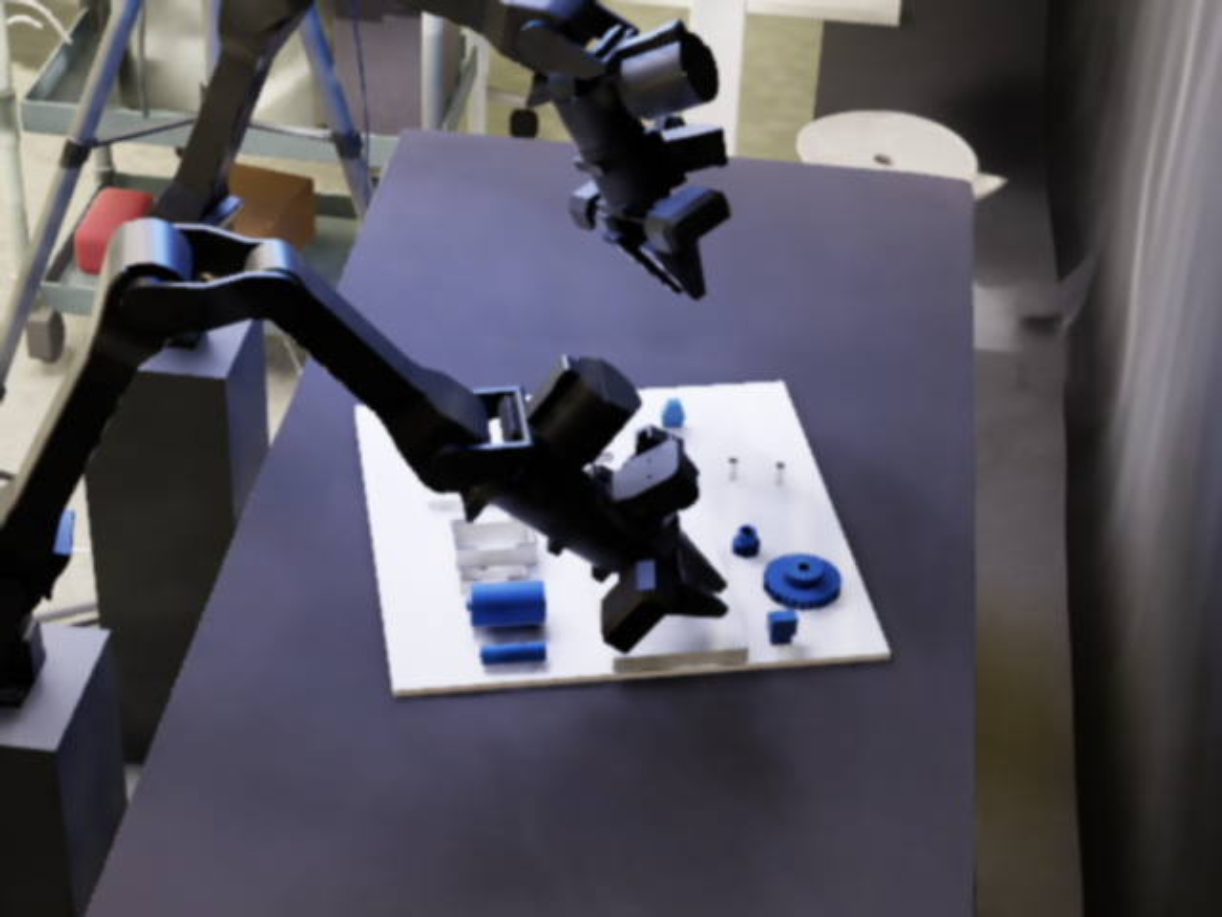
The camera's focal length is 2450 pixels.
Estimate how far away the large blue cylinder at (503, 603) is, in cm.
192.3
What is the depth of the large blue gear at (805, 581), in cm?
192.3
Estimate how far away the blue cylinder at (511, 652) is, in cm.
185.6
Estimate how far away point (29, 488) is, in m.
1.722
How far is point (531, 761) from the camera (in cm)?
178.4
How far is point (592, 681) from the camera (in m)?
1.859
